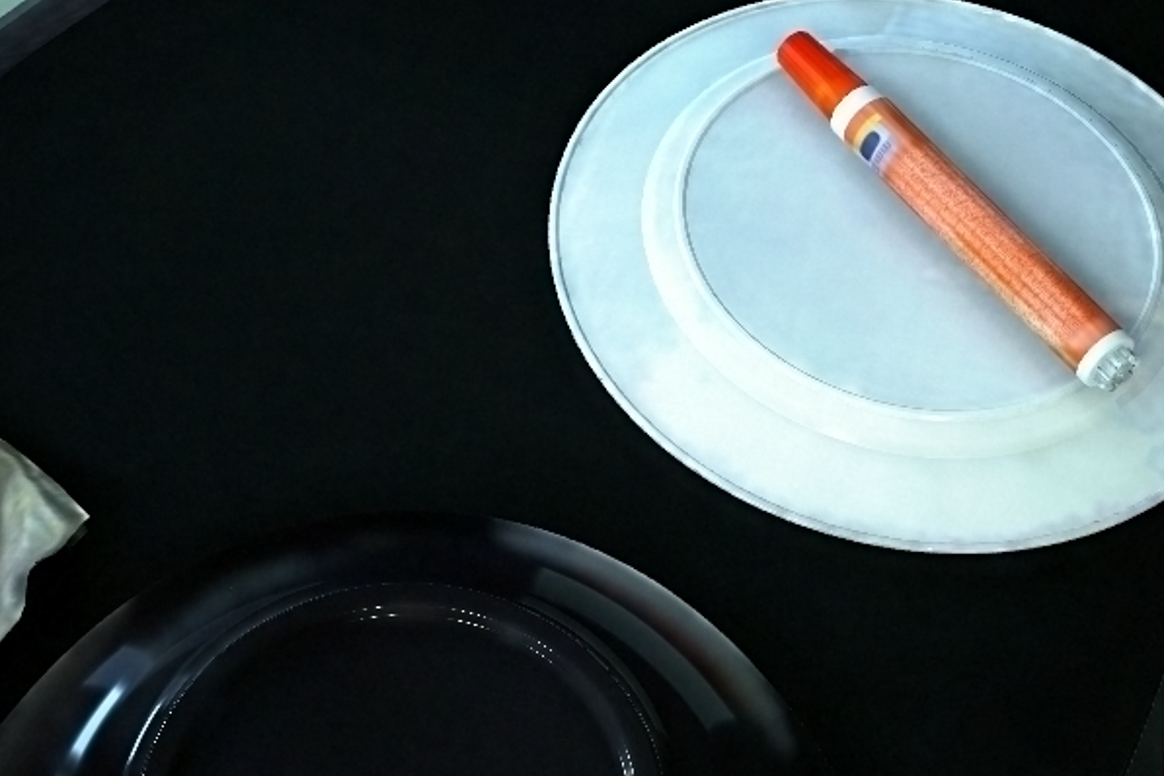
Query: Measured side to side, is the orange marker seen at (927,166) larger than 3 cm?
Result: No
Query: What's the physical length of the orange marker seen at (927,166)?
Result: 10.5 cm
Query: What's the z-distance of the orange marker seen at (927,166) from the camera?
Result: 60.4 cm
